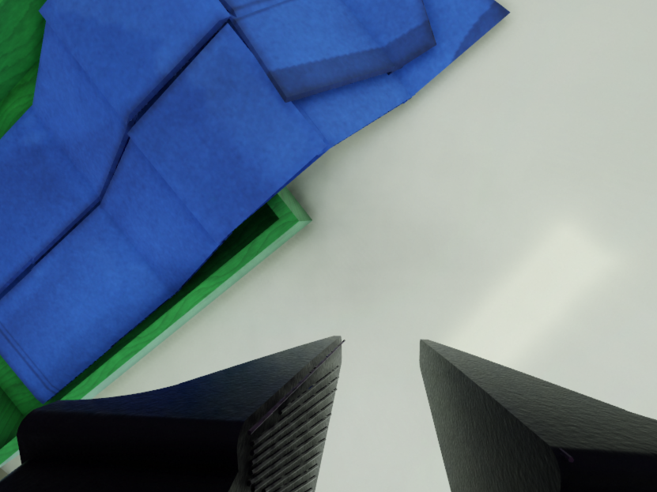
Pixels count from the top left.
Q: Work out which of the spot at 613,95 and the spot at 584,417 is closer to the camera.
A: The spot at 584,417.
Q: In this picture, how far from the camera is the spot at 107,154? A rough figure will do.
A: About 20 centimetres.
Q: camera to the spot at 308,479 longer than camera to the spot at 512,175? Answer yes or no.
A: No.
